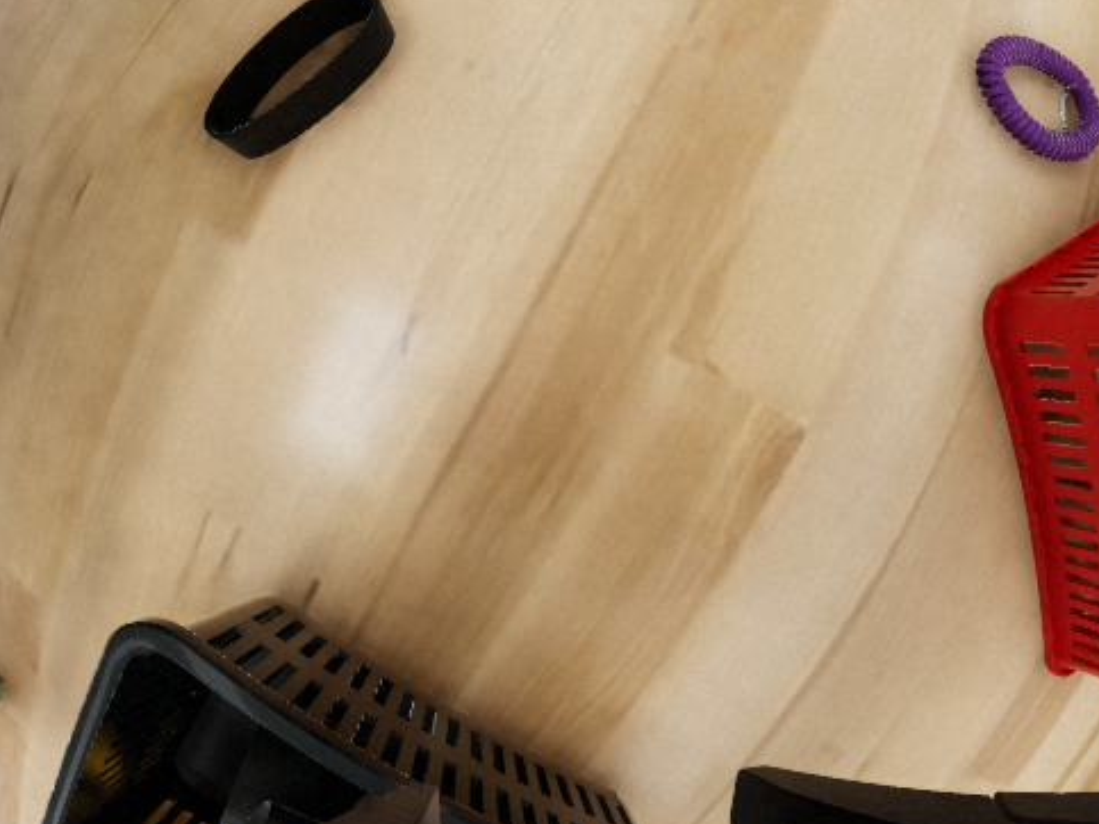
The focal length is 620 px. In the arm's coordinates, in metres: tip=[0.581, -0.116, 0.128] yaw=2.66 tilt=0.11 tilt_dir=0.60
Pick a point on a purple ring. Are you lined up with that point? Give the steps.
Purple ring: at (1061, 146)
Where the gripper would land: (565, 566)
Gap right in the picture ≈ 0.162 m
Gap up in the picture ≈ 0.124 m
Picture right, in the arm's axes = (cos(yaw), sin(yaw)) = (cos(2.66), sin(2.66)) = (-0.886, 0.463)
Picture up, in the arm's axes = (-sin(yaw), cos(yaw)) = (-0.463, -0.886)
Move = gap right × picture right + gap up × picture up = 0.162 × (-0.886, 0.463) + 0.124 × (-0.463, -0.886) = (-0.201, -0.035) m
New position = tip + move = (0.581, -0.116) + (-0.201, -0.035) = (0.380, -0.151) m
Length of the move = √((-0.201)² + (-0.035)²) = 0.204 m
Lined up (within 0.02 m)? 0.204 ≥ 0.02, so no
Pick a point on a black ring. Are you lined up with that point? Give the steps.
Black ring: at (285, 128)
Where the gripper would land: (565, 566)
Gap right in the picture ≈ -0.074 m
Gap up in the picture ≈ 0.115 m
Picture right, in the arm's axes = (cos(yaw), sin(yaw)) = (cos(2.66), sin(2.66)) = (-0.886, 0.463)
Picture up, in the arm's axes = (-sin(yaw), cos(yaw)) = (-0.463, -0.886)
Move = gap right × picture right + gap up × picture up = -0.074 × (-0.886, 0.463) + 0.115 × (-0.463, -0.886) = (0.012, -0.136) m
New position = tip + move = (0.581, -0.116) + (0.012, -0.136) = (0.593, -0.252) m
Length of the move = √(0.012² + (-0.136)²) = 0.137 m
Lined up (within 0.02 m)? 0.137 ≥ 0.02, so no
